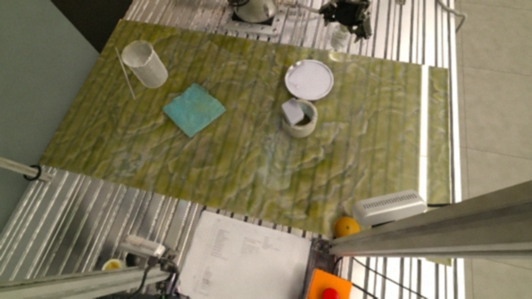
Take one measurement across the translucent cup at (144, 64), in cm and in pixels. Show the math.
Actual span: about 8.7 cm
Edges: (135, 73), (156, 54)
Span in the image = sqrt((156 - 135)^2 + (73 - 54)^2) = 28 px
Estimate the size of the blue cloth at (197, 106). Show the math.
Actual span: about 14.5 cm
Edges: (175, 124), (211, 95)
Span in the image = sqrt((211 - 175)^2 + (124 - 95)^2) = 46 px
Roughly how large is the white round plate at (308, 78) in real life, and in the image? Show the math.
Actual span: about 15.3 cm
Edges: (285, 80), (333, 80)
Span in the image = 333 - 285 = 48 px
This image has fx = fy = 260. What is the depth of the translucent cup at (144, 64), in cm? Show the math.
Depth = focal length * actual span / span in the image = 260 * 8.7 / 28 = 80.8 cm
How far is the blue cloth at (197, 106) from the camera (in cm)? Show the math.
Depth = focal length * actual span / span in the image = 260 * 14.5 / 46 = 82.0 cm
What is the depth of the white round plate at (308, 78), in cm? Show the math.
Depth = focal length * actual span / span in the image = 260 * 15.3 / 48 = 82.9 cm
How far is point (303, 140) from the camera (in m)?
0.763
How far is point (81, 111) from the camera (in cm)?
84.3
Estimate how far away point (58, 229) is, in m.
0.708
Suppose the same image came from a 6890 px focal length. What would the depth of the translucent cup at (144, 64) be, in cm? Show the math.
Depth = focal length * actual span / span in the image = 6890 * 8.7 / 28 = 2140.8 cm
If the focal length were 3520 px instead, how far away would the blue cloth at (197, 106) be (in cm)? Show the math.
Depth = focal length * actual span / span in the image = 3520 * 14.5 / 46 = 1109.6 cm
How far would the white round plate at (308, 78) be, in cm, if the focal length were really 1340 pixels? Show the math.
Depth = focal length * actual span / span in the image = 1340 * 15.3 / 48 = 427.1 cm
